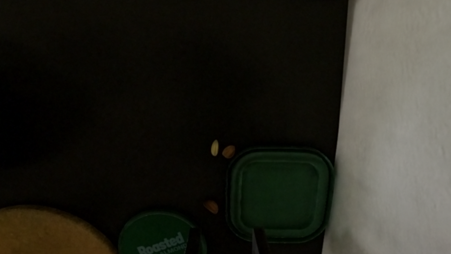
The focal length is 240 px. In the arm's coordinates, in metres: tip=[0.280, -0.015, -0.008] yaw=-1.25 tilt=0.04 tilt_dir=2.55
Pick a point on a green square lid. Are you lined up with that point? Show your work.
Green square lid: pixel (294, 195)
Going straight down, the gripper lands at: (226, 190)
Error right in the image ≈ 0.063 m
Error up in the image ≈ -0.006 m
Image right, in the arm's axes = (cos(yaw), sin(yaw)) = (cos(-1.25), sin(-1.25)) = (0.315, -0.949)
Image up, in the arm's axes = (-sin(yaw), cos(yaw)) = (0.949, 0.315)
Move = error right × image right + error up × image up = 0.063 × (0.315, -0.949) + (-0.006) × (0.949, 0.315) = (0.014, -0.062) m
Goal = tip + move = (0.280, -0.015) + (0.014, -0.062) = (0.294, -0.077) m
Length of the move = √(0.014² + (-0.062)²) = 0.064 m
Lined up (within 0.02 m)? 0.064 ≥ 0.02, so no
